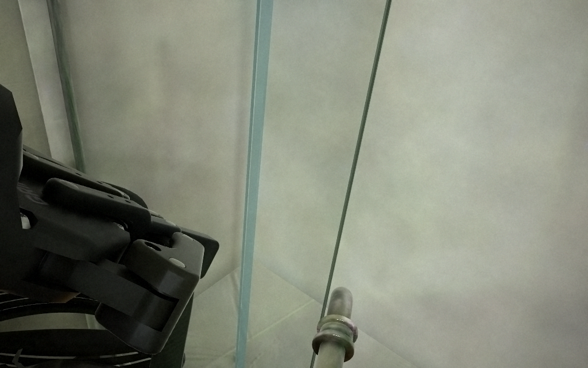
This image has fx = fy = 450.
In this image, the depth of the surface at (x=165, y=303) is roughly 131 mm.
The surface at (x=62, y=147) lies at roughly 1070 mm from the camera.
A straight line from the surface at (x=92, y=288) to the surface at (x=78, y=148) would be 1070 mm long.
